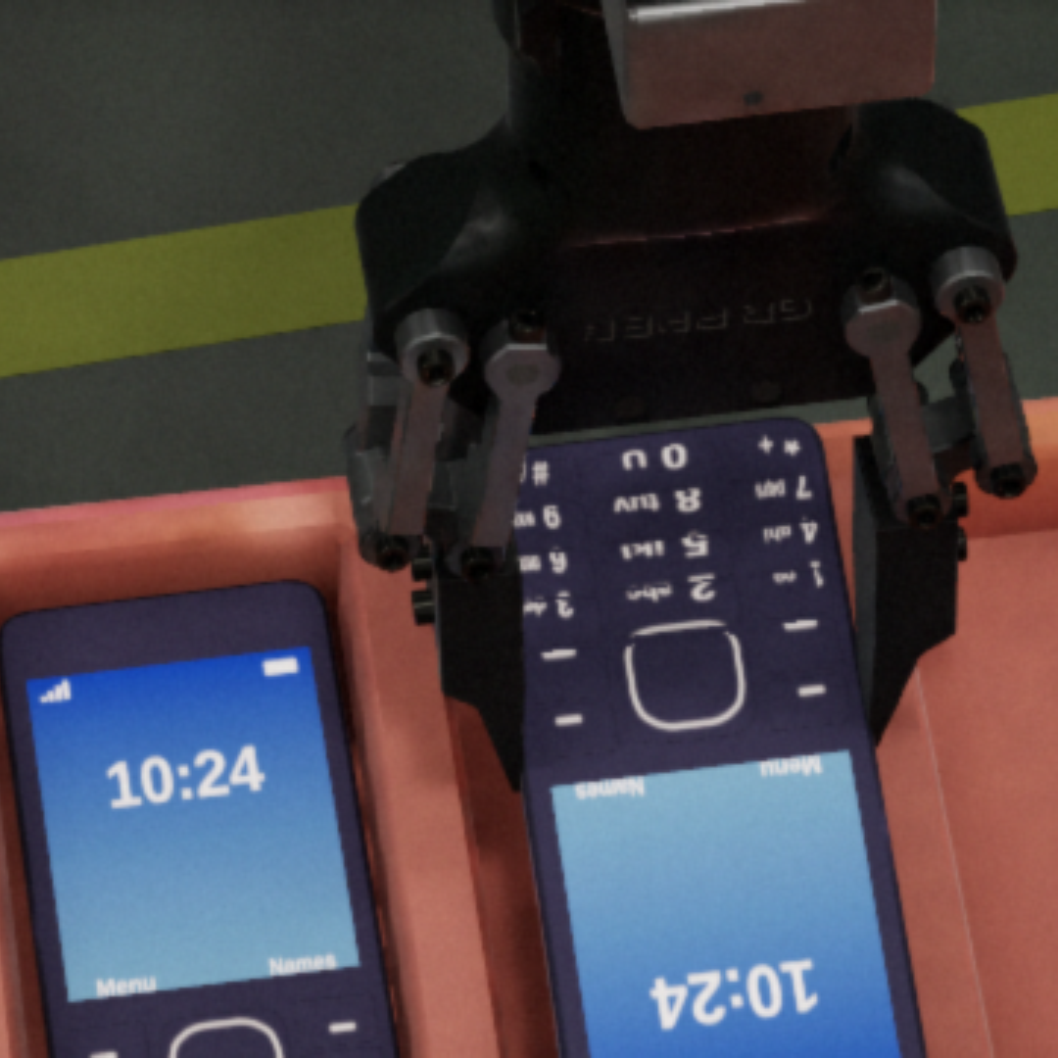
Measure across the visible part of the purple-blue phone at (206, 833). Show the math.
Physical span: about 5.5 cm
Endpoints: (20, 858), (361, 814)
Apparent span = sqrt((361 - 20)^2 + (858 - 814)^2) = 344 px
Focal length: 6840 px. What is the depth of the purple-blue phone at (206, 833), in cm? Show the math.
Depth = focal length * physical span / apparent span = 6840 * 5.5 / 344 = 109.4 cm
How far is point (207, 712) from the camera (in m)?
1.110
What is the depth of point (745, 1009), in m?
1.038
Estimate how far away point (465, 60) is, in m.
2.123
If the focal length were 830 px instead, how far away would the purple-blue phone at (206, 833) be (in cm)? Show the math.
Depth = focal length * physical span / apparent span = 830 * 5.5 / 344 = 13.3 cm
